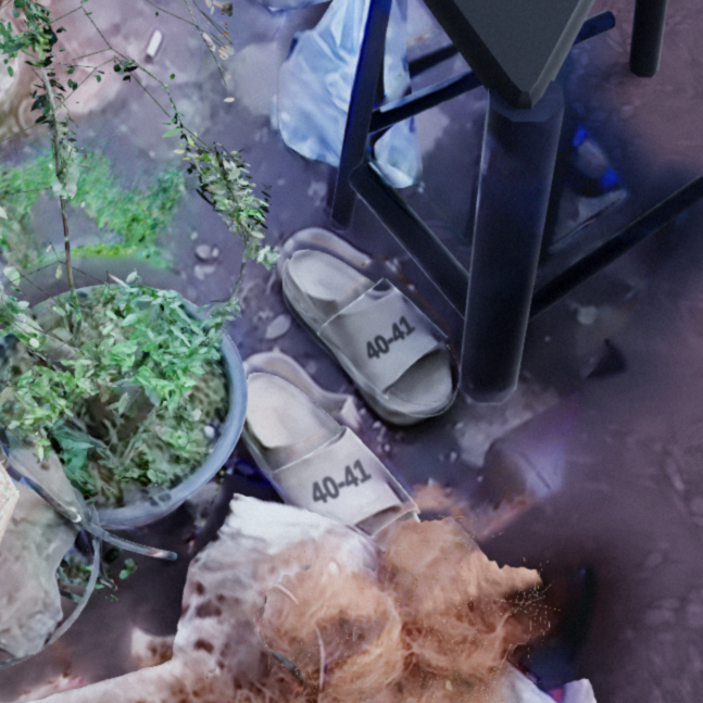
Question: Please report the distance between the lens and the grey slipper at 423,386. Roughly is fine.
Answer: 1.4 metres

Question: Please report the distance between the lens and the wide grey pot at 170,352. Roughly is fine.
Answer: 1.3 metres

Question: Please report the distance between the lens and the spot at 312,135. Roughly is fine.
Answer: 1.6 metres

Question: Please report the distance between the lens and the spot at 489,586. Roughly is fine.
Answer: 1.2 metres

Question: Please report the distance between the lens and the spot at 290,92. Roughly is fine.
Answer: 1.6 metres

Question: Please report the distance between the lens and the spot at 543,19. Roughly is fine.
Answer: 1.1 metres

